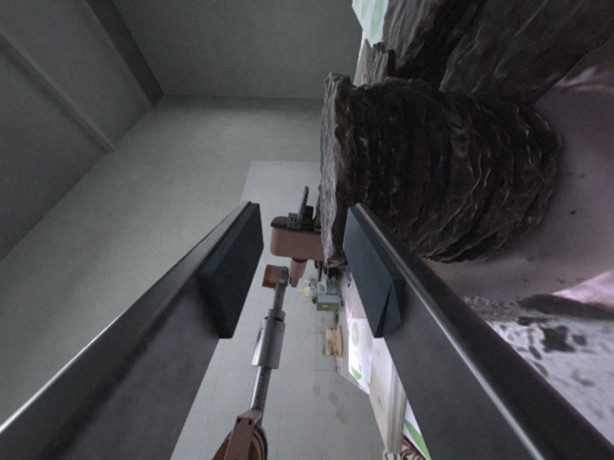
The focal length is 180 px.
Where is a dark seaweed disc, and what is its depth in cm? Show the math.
Position in the image: (336, 206)
Endpoints: (334, 266), (342, 74)
Span in the image = sqrt((342 - 334)^2 + (266 - 74)^2) = 192 px
True span ≈ 14.9 cm
Distance = focal length * true span / span in the image = 180 * 14.9 / 192 = 14.0 cm
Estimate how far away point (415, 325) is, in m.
0.034
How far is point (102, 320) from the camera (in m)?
1.274
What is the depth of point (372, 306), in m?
0.048
